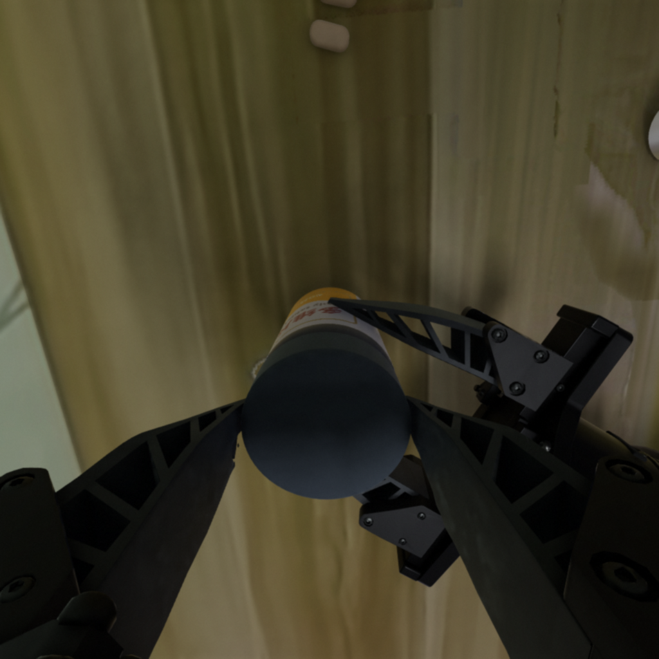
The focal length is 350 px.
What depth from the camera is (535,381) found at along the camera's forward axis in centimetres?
13.0

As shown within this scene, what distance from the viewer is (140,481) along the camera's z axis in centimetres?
7.8

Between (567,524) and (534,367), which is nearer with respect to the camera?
(567,524)

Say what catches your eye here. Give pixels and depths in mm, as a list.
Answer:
- pill (318, 31): 164 mm
- grey screw cap (303, 405): 103 mm

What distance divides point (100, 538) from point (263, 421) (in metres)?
0.05

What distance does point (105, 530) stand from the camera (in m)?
0.06

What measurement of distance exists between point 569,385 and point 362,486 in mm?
91

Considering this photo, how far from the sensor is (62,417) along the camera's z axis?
0.758 ft

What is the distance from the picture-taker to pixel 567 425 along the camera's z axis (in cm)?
13.2

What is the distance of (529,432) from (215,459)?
116mm

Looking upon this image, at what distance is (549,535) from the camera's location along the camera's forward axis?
0.07 m

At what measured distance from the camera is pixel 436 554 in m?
0.16

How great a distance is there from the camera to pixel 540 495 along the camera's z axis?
0.201 ft

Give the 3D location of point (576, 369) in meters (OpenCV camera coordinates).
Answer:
(0.096, 0.015, 0.137)

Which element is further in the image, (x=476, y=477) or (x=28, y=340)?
(x=28, y=340)

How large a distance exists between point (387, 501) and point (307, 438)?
0.07 meters

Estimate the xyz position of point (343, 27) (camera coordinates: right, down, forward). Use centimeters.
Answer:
(0.6, -14.2, 16.4)

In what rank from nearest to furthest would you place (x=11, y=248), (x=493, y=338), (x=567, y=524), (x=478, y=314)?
(x=567, y=524) < (x=493, y=338) < (x=478, y=314) < (x=11, y=248)
